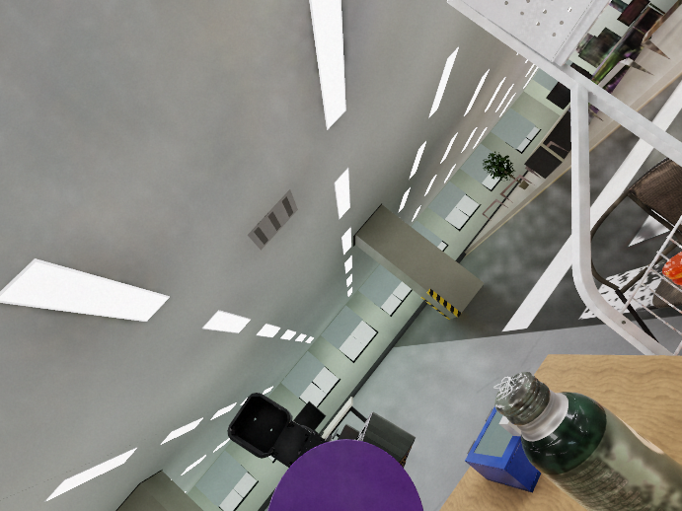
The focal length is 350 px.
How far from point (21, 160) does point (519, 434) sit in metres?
1.853

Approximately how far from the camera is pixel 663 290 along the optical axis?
1354 millimetres

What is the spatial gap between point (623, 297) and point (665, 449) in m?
1.564

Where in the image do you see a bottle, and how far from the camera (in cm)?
(560,436), 21.6 cm

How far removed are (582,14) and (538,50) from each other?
2.66 inches

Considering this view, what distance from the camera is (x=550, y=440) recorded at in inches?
8.65

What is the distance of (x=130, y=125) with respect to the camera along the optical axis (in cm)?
170.5

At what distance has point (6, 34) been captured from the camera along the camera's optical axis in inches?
46.81

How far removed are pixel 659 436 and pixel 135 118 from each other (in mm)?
2019

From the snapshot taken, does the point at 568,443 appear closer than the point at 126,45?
Yes

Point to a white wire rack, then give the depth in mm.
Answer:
(560, 48), 461 mm

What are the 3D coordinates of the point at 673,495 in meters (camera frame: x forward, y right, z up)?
(0.197, 0.213, -0.155)

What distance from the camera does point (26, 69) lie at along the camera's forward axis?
50.32 inches

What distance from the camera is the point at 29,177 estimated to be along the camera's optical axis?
148.4cm

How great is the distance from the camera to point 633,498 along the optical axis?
0.198 meters

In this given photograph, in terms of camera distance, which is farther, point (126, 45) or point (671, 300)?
point (126, 45)

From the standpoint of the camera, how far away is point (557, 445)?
21.5 cm

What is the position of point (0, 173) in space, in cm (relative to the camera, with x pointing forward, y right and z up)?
(139.6, -126.4, 28.8)
